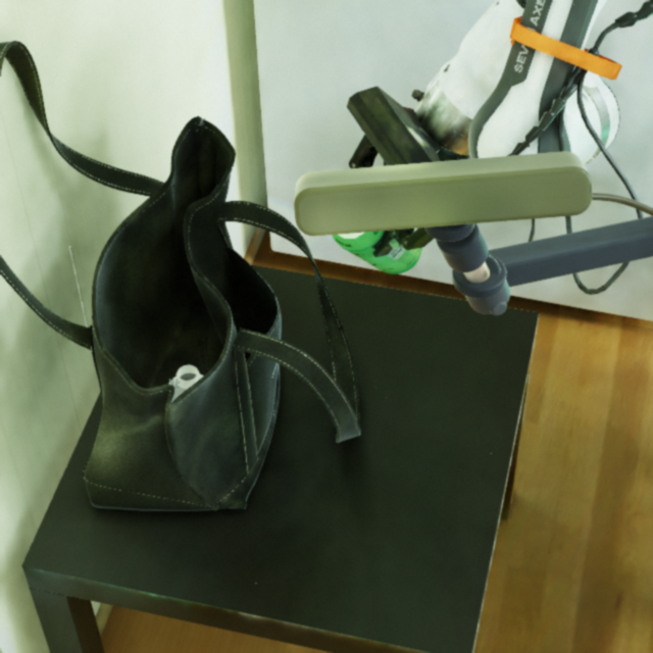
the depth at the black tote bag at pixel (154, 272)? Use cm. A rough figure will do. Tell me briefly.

About 175 cm.

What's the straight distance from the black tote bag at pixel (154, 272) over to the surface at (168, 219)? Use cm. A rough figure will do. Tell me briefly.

Around 8 cm, point to point.

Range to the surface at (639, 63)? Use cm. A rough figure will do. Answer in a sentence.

I'd say 209 cm.

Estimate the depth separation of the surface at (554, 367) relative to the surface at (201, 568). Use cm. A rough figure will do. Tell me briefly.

77 cm.

